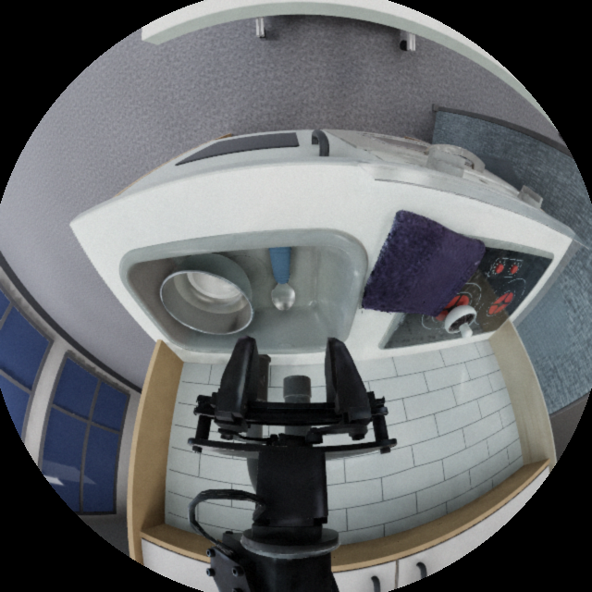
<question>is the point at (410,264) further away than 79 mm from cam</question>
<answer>Yes.</answer>
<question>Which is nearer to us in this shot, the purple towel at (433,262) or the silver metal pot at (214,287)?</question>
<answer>The purple towel.</answer>
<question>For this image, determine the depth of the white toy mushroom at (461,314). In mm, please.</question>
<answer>About 194 mm.</answer>
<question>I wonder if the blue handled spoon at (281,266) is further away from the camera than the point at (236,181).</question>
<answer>Yes.</answer>
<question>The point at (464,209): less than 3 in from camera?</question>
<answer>No.</answer>
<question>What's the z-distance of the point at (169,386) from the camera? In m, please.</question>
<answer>About 0.267 m.</answer>
